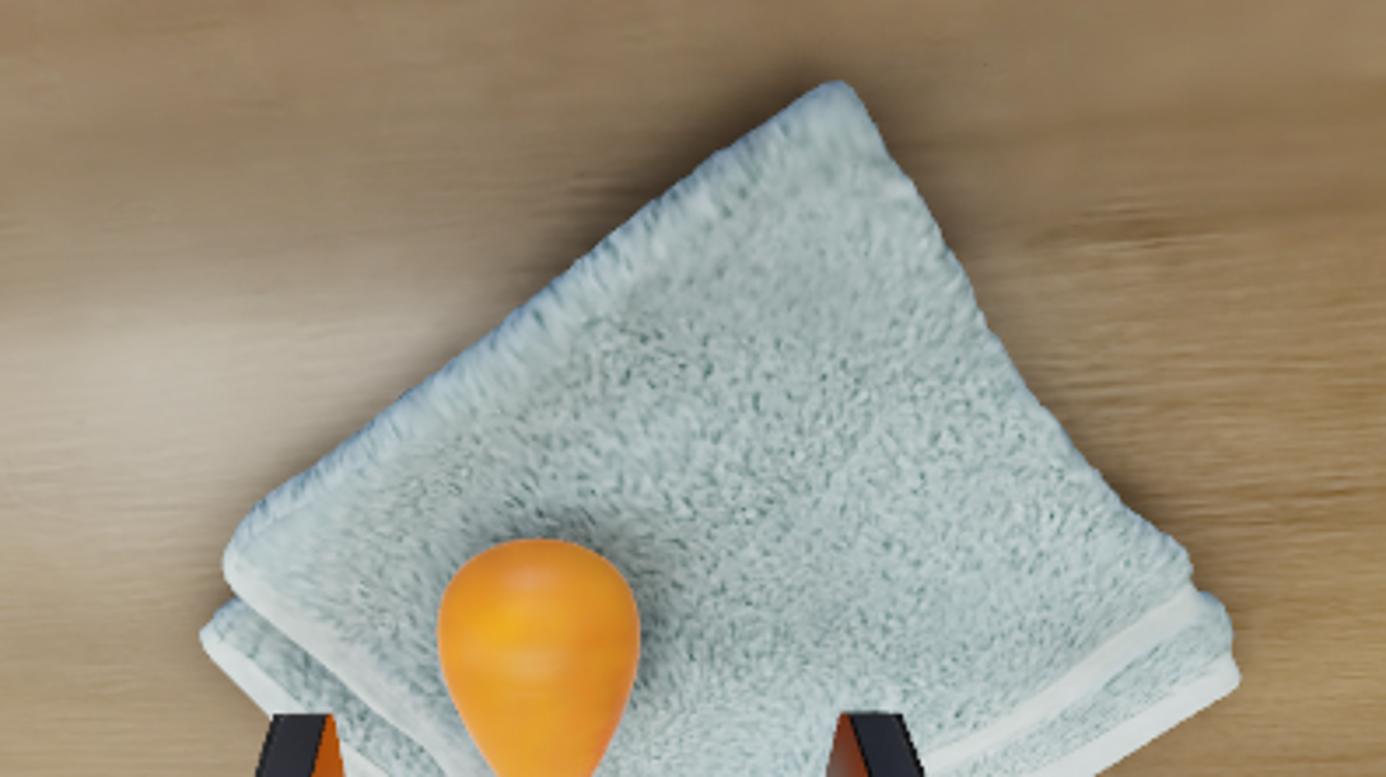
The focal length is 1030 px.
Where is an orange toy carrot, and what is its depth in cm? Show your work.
Location: (540, 691)
Edge pixels: (445, 680), (633, 680)
Size in pixels = 633 - 445 = 188 px
Physical size ~ 3.8 cm
Depth = focal length * physical size / size in pixels = 1030 * 3.8 / 188 = 20.8 cm
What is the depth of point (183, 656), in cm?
25.3
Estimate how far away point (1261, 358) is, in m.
0.215
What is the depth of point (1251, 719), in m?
0.256
